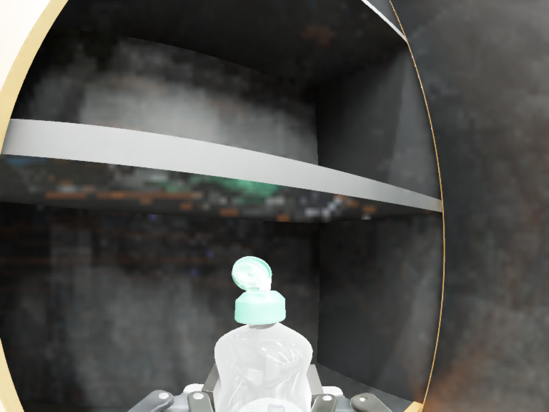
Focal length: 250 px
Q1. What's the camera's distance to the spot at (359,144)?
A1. Approximately 45.3 cm

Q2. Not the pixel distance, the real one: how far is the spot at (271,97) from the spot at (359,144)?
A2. Approximately 21.0 cm

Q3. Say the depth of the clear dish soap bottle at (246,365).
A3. Approximately 11.4 cm

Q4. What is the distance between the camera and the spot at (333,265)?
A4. Approximately 48.9 cm

